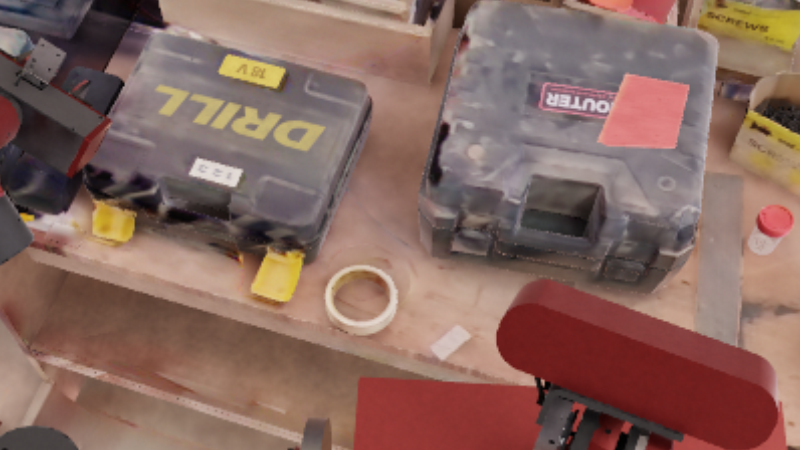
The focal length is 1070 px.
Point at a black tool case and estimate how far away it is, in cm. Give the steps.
Position in the image: (509, 171)
Edge pixels: (436, 122), (703, 167)
Span in pixels = sqrt((703 - 436)^2 + (167 - 122)^2) = 271 px
Actual span: about 31.9 cm
Distance = focal length * actual span / span in pixels = 1070 * 31.9 / 271 = 126.0 cm
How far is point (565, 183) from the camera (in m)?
1.268
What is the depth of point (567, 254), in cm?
131.0
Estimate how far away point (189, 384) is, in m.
1.914
